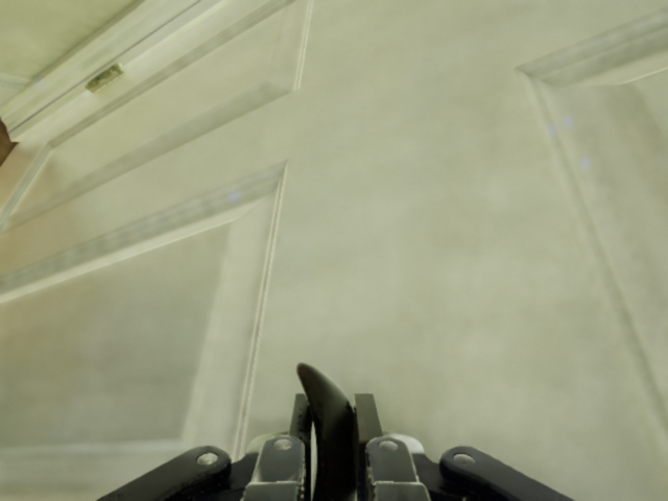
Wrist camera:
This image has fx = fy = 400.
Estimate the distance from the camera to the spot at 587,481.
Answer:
Estimated at 134 mm.
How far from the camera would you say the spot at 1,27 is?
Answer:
Roughly 687 mm.
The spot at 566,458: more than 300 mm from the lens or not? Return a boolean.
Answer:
false
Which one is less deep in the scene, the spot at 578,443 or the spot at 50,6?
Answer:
The spot at 578,443, I think.
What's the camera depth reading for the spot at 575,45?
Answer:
About 236 mm from the camera.
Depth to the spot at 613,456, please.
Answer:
About 134 mm from the camera.
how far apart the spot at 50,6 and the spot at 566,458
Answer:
~912 mm
